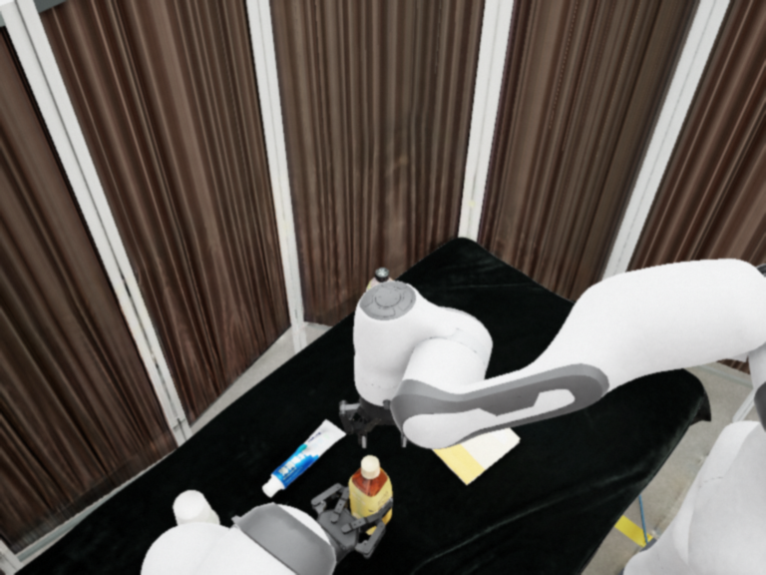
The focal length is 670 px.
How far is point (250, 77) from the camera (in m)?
1.533
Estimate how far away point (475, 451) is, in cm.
132.8
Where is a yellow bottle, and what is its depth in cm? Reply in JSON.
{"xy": [368, 500], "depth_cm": 111.0}
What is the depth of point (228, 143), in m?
1.557
